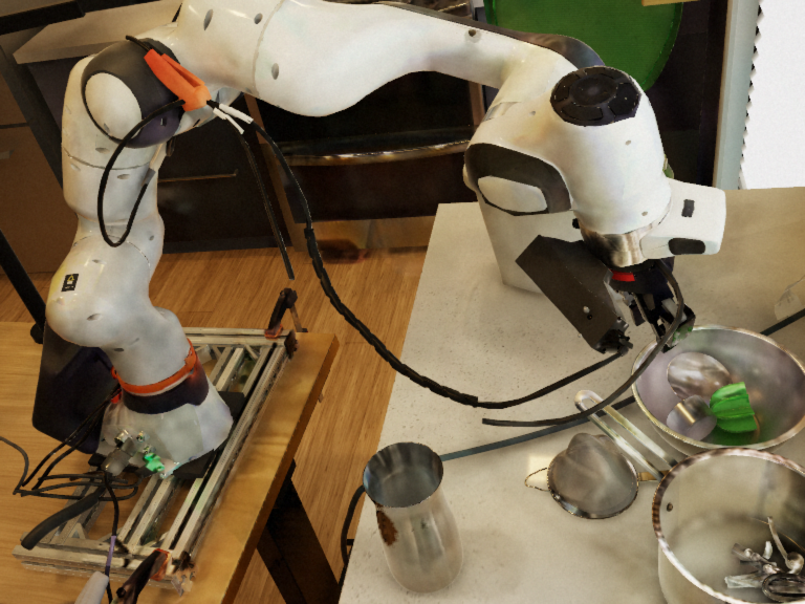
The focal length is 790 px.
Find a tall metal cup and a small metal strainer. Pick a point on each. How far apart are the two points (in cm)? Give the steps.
Tall metal cup: pixel (429, 540), depth ≈ 78.6 cm
Small metal strainer: pixel (593, 494), depth ≈ 87.9 cm
Gap across the image ≈ 18.9 cm
Depth gap = 87.9 - 78.6 = 9.3 cm
Total distance = √(gap across the image² + depth gap²) = √(18.9² + 9.3²) = 21.1 cm
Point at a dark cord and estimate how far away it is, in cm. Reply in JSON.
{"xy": [524, 438], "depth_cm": 97.0}
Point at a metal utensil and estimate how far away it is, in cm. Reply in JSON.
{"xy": [773, 578], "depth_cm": 77.0}
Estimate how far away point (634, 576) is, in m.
0.822
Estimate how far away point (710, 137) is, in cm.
244.3
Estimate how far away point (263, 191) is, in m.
0.729
